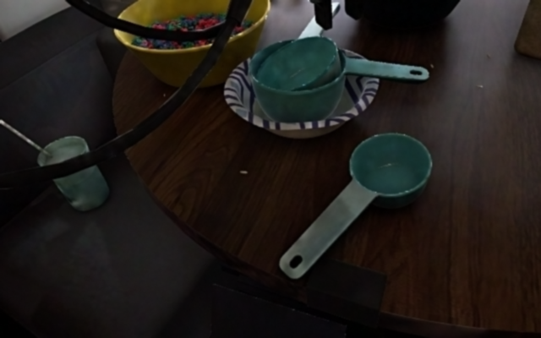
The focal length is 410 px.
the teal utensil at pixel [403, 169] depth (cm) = 34
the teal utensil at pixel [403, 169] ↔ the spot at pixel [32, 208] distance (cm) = 136
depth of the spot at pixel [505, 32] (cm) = 49
